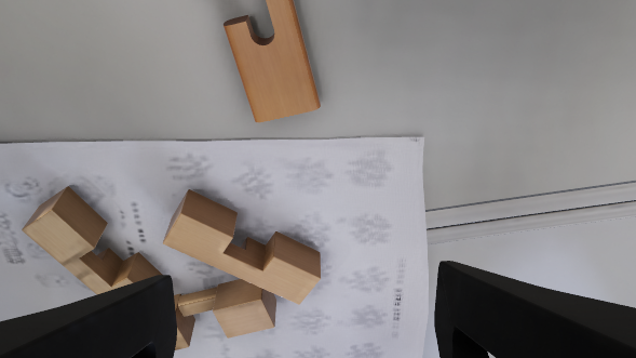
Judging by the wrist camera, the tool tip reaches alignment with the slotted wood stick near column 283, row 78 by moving up.
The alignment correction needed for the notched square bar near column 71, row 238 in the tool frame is 10.4 cm left and 5.0 cm down.
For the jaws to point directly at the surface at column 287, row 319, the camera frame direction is down.
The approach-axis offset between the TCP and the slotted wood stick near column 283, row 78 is 12.9 cm.
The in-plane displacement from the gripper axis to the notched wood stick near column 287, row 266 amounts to 1.1 cm left and 6.5 cm down.
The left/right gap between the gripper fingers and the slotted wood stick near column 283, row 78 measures 1.1 cm left.
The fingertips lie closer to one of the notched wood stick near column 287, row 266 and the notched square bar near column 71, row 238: the notched wood stick.
